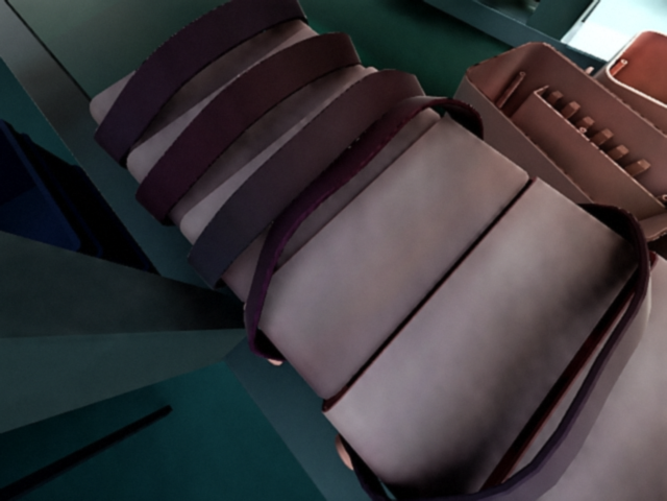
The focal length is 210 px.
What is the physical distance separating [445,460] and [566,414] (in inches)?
1.79

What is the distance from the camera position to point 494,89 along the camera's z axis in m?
0.209

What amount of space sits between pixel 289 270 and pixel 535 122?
25.8 centimetres

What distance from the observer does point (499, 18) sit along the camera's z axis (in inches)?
10.33

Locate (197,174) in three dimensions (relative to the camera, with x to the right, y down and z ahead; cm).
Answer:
(-7.4, -4.1, 11.5)

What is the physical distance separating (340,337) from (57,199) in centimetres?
90.0

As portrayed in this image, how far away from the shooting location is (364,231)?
109 millimetres

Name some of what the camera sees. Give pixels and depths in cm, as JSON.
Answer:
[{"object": "box", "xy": [265, 116], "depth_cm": 13.5}]

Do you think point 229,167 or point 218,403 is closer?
point 229,167

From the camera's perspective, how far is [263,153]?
0.411 feet

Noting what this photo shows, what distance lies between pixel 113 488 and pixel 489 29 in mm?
1448

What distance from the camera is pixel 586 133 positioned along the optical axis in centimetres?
18.0

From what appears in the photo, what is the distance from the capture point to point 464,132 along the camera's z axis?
12.3 centimetres

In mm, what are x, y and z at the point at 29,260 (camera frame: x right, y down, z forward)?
(-88, 3, 61)

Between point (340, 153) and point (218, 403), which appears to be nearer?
point (340, 153)

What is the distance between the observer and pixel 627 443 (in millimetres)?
81

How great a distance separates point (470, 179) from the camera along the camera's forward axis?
11.5cm

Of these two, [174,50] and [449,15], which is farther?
[449,15]
